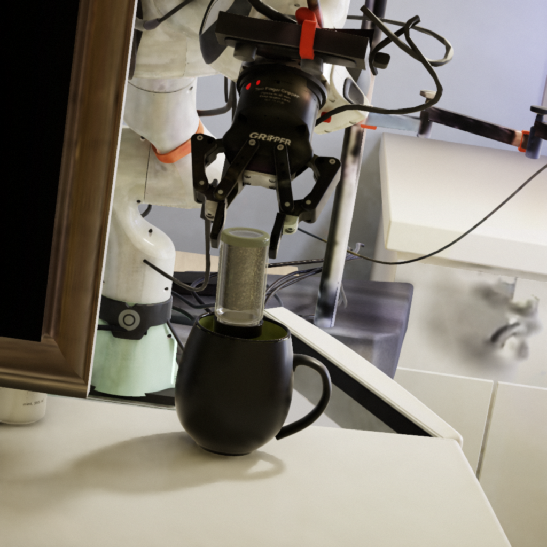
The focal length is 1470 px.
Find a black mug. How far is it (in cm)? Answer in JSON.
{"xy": [236, 393], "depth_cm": 126.9}
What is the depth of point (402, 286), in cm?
284.2
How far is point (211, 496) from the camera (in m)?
1.21
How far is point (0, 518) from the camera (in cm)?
111.3
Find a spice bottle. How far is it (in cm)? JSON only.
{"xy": [235, 275], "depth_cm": 127.7}
